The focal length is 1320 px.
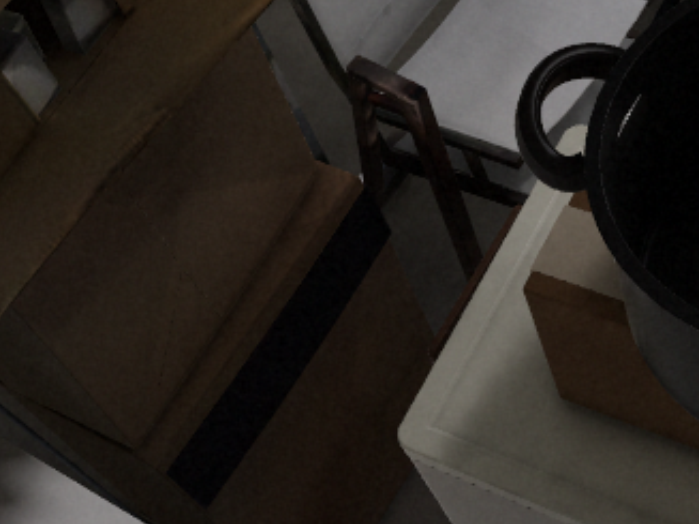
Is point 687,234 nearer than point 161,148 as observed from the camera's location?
Yes

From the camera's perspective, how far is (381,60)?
249.6 centimetres

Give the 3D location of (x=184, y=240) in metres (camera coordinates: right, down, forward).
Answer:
(-0.226, -0.030, 1.874)

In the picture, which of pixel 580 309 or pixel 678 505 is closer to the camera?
pixel 580 309

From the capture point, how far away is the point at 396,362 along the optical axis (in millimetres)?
2431

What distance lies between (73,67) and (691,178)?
979 mm

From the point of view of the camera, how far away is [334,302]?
2.16 m

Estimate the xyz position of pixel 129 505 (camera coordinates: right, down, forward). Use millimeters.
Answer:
(-427, 477, 2650)

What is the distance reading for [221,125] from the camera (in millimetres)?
1853

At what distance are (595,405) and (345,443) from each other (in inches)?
59.79

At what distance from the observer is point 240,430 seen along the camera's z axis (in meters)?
2.07

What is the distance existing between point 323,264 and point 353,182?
0.449 ft

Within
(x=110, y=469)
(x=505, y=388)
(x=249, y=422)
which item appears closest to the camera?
(x=505, y=388)

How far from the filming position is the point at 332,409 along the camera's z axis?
2.29 m

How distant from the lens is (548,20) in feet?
7.84

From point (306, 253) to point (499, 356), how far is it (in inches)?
44.28

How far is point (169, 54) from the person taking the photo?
1582mm
